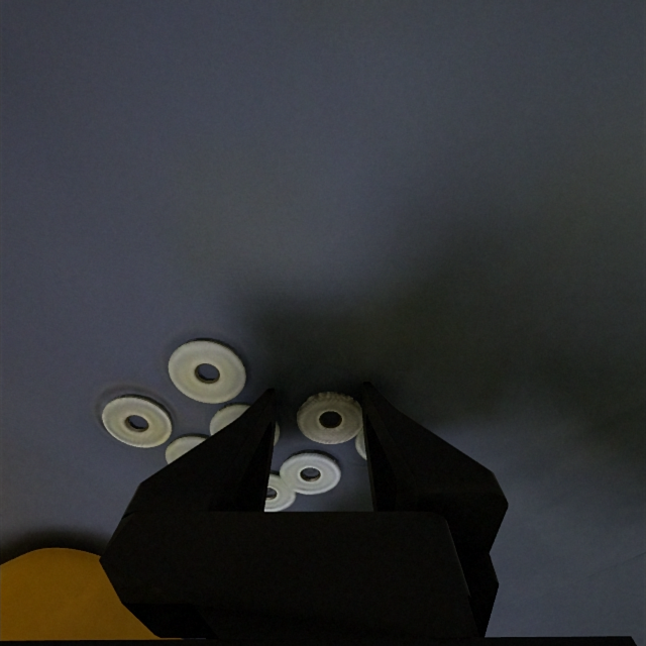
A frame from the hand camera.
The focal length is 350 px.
which is deeper the surface at column 110, row 421 or the surface at column 409, row 486 Answer: surface at column 110, row 421
is the camera less than 0.09 m away from the washer at column 316, row 406 Answer: No
depth from camera for the surface at column 194, row 616
Use metres. A rough figure will do. Answer: 0.09
What's the depth of the surface at column 239, row 615 in this frame? Use metres. A rough figure will do. Answer: 0.06
What's the distance from my viewpoint to the surface at column 422, row 443? Use metres. A rough figure will do. Answer: 0.09
What's the distance to the surface at column 466, row 496 from the camera position? Use metres. A rough figure will do. Answer: 0.08
Estimate the true distance between the washer at column 316, row 406 and the surface at column 466, row 496. Use metres. A rough figure will do. Answer: 0.09
